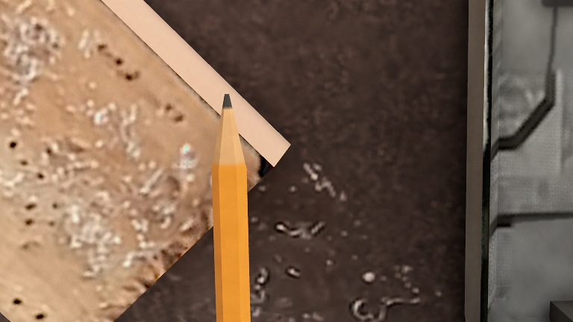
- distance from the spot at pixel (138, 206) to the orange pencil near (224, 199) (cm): 5.9
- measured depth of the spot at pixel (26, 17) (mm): 186
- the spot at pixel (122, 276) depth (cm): 19.7
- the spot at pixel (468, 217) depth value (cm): 26.0
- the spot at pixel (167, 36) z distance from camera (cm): 23.2
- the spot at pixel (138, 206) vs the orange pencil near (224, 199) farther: spot at pixel (138, 206)
